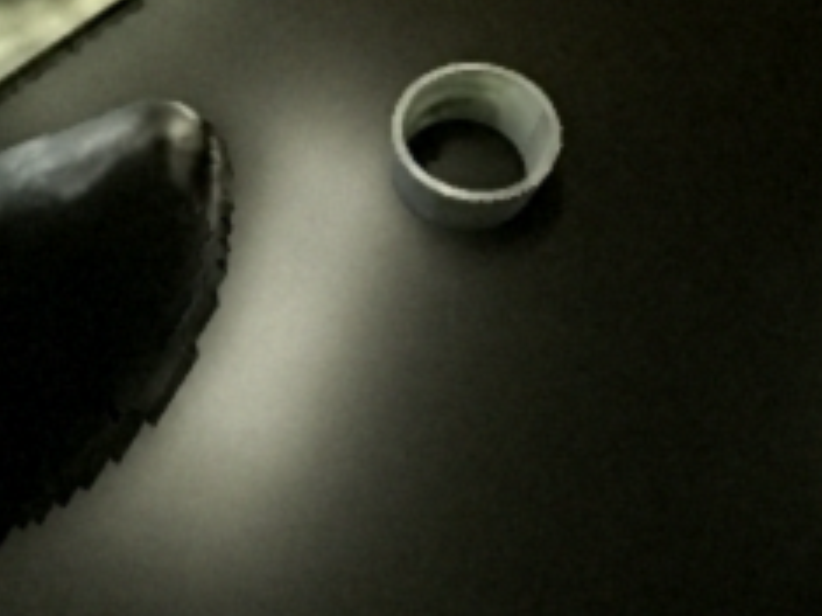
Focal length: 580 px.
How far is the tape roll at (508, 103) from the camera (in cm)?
32.3
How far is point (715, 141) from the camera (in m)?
0.361
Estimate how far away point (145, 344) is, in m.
0.303
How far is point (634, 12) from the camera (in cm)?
39.4
